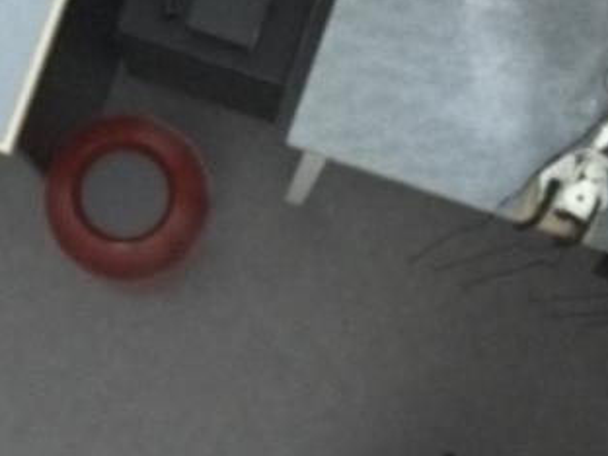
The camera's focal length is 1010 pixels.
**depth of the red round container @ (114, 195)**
1.91 m.

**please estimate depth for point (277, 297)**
2.41 m.

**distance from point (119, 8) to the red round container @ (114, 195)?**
0.54 m.

